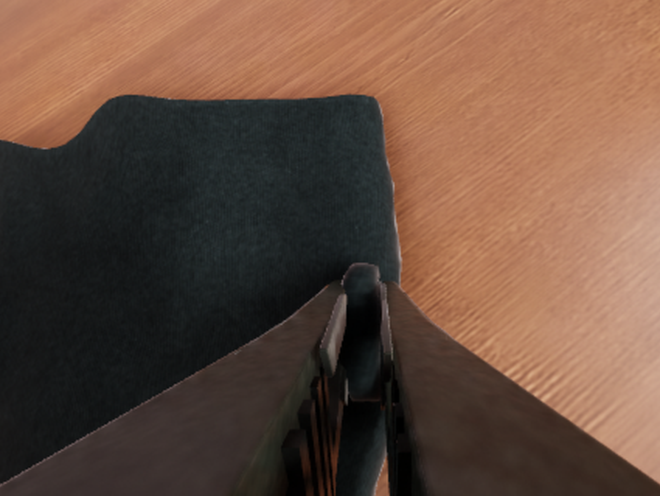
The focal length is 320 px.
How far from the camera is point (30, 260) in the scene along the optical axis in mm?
142

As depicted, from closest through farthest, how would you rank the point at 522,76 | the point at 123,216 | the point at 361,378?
the point at 361,378, the point at 522,76, the point at 123,216

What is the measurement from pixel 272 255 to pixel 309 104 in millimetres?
60

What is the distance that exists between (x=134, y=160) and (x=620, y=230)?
183 millimetres

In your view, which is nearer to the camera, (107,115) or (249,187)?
(249,187)

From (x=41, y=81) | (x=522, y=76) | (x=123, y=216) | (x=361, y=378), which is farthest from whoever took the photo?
(x=41, y=81)

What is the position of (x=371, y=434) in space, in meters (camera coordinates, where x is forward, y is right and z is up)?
(0.090, 0.012, -0.048)

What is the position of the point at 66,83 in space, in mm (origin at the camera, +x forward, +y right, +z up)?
(184, -134, 87)

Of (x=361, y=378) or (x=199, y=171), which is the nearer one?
(x=361, y=378)

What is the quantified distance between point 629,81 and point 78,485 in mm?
172

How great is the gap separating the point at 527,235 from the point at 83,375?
15.7cm

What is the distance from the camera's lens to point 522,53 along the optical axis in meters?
0.116

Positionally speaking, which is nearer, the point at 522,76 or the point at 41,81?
the point at 522,76

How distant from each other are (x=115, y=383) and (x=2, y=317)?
5.5 centimetres

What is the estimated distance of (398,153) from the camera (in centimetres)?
12.5

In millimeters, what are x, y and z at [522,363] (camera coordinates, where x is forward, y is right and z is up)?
(101, 63, -37)

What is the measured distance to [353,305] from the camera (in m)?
0.078

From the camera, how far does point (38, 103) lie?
18.6cm

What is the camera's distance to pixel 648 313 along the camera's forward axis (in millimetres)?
92

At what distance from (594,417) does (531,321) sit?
3.1cm

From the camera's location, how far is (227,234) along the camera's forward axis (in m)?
0.124

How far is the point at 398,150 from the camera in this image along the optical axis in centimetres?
12.5

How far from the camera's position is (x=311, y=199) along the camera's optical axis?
0.113m
